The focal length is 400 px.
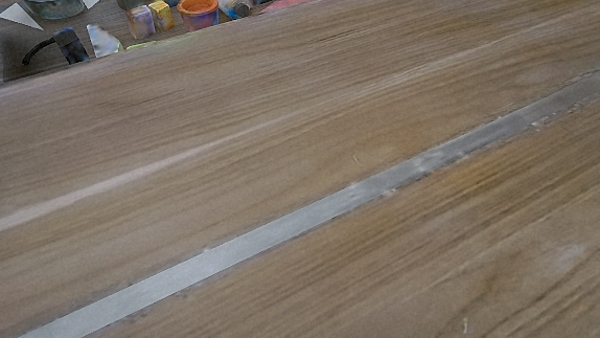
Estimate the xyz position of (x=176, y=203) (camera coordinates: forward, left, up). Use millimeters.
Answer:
(280, 83, -24)

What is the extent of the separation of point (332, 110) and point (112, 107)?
188 mm

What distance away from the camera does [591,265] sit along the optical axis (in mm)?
224

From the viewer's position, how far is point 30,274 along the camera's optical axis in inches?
9.92

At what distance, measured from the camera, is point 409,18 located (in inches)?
16.82

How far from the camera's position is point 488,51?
0.376 m

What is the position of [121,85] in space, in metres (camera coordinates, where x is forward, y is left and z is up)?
(0.378, 0.160, 0.075)

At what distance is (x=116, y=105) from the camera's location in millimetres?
359

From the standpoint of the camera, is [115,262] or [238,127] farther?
[238,127]

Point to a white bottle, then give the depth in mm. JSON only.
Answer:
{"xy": [237, 2], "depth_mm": 669}

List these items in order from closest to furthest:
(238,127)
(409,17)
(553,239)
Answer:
(553,239), (238,127), (409,17)

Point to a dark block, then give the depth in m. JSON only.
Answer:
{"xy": [68, 42], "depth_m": 0.604}

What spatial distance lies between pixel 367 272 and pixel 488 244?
77mm

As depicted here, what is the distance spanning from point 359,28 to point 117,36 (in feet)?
1.458

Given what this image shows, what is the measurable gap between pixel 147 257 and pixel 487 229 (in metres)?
0.211

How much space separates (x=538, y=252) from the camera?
0.233m

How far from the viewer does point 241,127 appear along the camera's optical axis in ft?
1.076

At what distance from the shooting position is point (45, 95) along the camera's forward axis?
37.5cm

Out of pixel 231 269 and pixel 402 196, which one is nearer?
pixel 231 269
